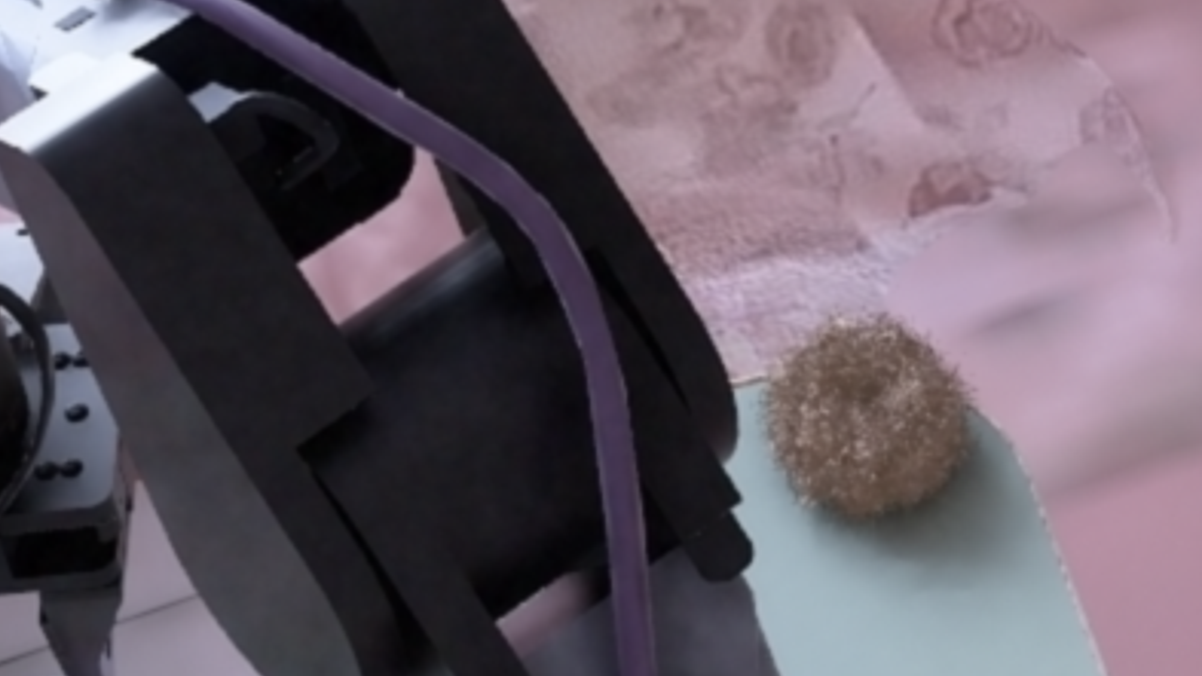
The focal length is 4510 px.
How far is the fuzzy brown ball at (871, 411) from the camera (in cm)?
127.5
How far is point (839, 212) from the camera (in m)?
1.619
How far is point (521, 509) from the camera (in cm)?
81.2
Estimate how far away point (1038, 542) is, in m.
1.259
